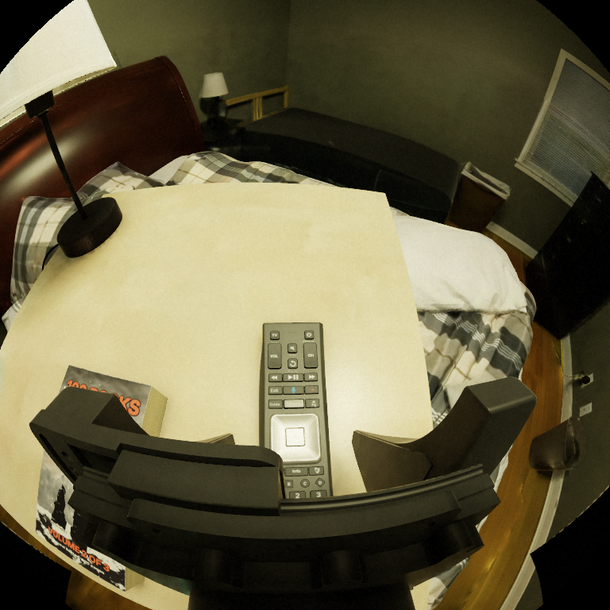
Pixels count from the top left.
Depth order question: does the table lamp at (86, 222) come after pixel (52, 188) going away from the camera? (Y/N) N
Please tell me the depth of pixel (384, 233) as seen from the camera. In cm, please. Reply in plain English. Seen from the camera, pixel (384, 233) lies at a depth of 32.9 cm.
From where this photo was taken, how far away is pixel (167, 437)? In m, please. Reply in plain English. The camera sees pixel (167, 437) at a depth of 0.175 m.
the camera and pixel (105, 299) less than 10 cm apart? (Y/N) N
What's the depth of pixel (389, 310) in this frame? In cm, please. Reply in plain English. Pixel (389, 310) sits 25.7 cm from the camera.
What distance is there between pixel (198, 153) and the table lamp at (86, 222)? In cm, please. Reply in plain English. A straight line from pixel (198, 153) to the table lamp at (86, 222) would be 109.3 cm long.
